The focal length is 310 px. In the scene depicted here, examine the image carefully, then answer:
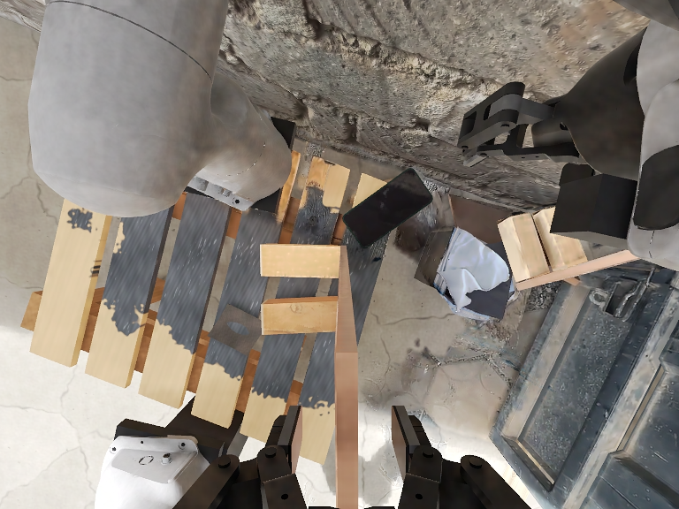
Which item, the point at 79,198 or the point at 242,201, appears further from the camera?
the point at 242,201

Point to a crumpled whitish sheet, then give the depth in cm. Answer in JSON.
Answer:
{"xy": [484, 266], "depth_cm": 80.6}

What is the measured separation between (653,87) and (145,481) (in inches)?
29.60

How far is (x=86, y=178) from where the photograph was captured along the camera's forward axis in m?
0.209

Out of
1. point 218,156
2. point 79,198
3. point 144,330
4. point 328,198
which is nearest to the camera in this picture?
point 79,198

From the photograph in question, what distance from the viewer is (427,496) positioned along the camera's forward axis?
0.108 m

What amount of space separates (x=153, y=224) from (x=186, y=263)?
10.3 cm

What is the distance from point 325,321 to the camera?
59.4cm

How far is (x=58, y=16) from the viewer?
19.7cm

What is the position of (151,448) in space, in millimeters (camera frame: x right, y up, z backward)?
(-359, -371, -598)

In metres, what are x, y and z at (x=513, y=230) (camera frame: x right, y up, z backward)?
(0.414, 0.058, -0.744)

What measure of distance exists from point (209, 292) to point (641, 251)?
25.62 inches

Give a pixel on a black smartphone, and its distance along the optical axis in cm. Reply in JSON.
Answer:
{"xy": [366, 232], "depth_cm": 61.7}

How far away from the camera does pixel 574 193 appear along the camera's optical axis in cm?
14.6

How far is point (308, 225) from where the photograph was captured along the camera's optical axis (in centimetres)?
62.6

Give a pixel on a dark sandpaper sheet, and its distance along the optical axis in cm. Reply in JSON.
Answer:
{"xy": [244, 342], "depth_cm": 63.9}

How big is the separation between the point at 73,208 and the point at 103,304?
0.660 feet

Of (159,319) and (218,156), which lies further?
(159,319)

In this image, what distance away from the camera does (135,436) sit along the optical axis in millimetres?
598

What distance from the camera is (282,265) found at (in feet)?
1.925
